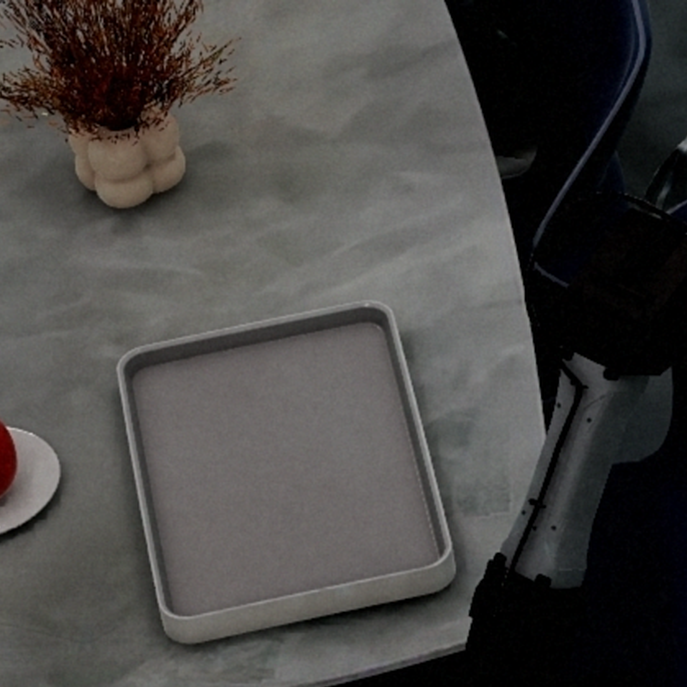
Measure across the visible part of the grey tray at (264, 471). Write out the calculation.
Actual span ~ 26.7 cm
Edges: (139, 501), (426, 440)
Span in the image = sqrt((426 - 139)**2 + (501 - 440)**2) = 293 px
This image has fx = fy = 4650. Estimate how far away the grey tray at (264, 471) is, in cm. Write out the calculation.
Depth = focal length * actual span / span in the image = 4650 * 26.7 / 293 = 423.7 cm
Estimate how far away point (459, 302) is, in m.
4.458
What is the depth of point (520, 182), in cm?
506.4
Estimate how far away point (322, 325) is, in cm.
441.7
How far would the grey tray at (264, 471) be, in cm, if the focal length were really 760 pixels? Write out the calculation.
Depth = focal length * actual span / span in the image = 760 * 26.7 / 293 = 69.3 cm
